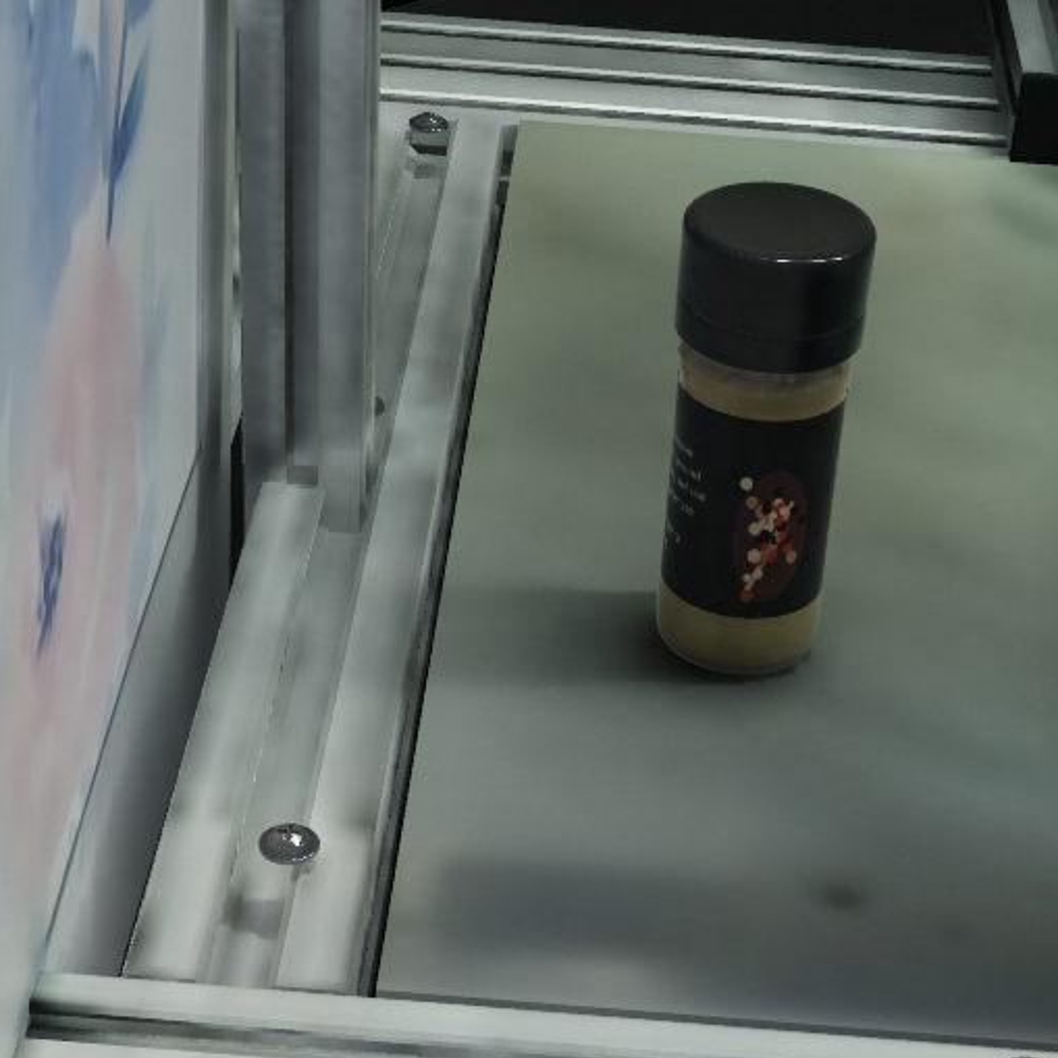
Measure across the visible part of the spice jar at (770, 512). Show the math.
Real size: about 3.7 cm
Endpoints: (667, 500), (831, 520)
Size in the image = sqrt((831 - 667)^2 + (520 - 500)^2) = 165 px
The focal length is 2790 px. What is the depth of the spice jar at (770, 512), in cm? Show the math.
Depth = focal length * real size / size in the image = 2790 * 3.7 / 165 = 62.6 cm
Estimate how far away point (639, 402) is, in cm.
74.1
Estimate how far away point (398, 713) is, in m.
0.619
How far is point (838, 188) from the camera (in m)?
0.864
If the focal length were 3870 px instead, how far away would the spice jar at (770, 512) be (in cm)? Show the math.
Depth = focal length * real size / size in the image = 3870 * 3.7 / 165 = 86.8 cm
